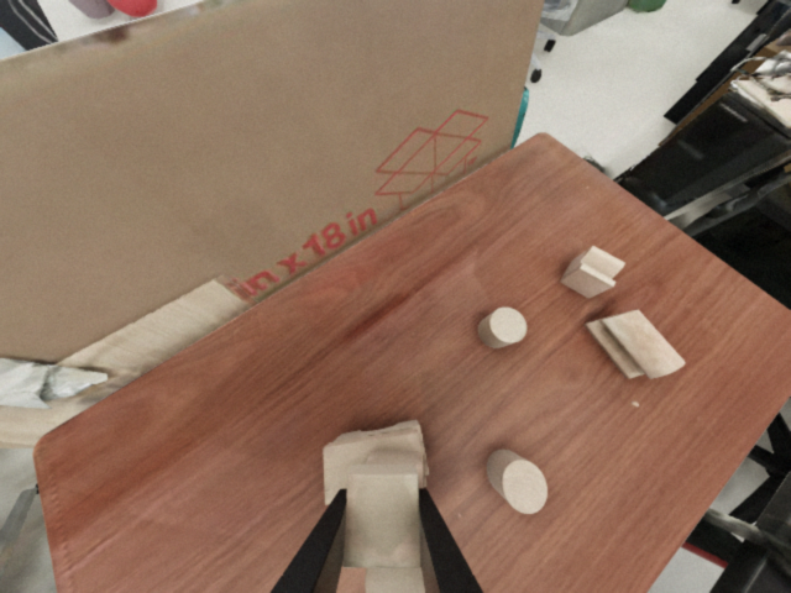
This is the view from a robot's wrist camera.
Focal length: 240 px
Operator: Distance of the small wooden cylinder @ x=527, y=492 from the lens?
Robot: 6.0 inches or so.
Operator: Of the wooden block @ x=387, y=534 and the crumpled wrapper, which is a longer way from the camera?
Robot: Looks like the crumpled wrapper.
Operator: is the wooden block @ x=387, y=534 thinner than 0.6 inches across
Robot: no
